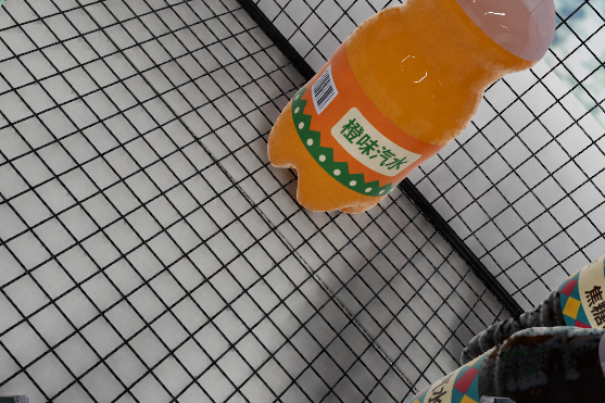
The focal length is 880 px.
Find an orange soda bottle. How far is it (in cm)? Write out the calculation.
Location: (457, 46)
Endpoints: (370, 16), (471, 120)
Size in pixels = sqrt((471 - 370)^2 + (120 - 16)^2) = 145 px
Real size: about 5.7 cm
Depth = focal length * real size / size in pixels = 880 * 5.7 / 145 = 34.6 cm
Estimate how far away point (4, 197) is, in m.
0.296
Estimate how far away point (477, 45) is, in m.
0.314
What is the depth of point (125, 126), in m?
0.351
